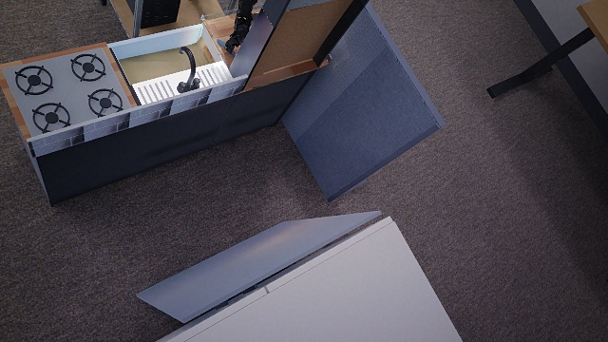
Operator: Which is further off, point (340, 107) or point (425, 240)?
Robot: Point (425, 240)
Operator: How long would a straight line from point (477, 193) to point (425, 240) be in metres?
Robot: About 0.48 m
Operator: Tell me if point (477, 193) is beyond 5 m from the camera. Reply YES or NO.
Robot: NO
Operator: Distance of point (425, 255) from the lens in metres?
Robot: About 2.26 m
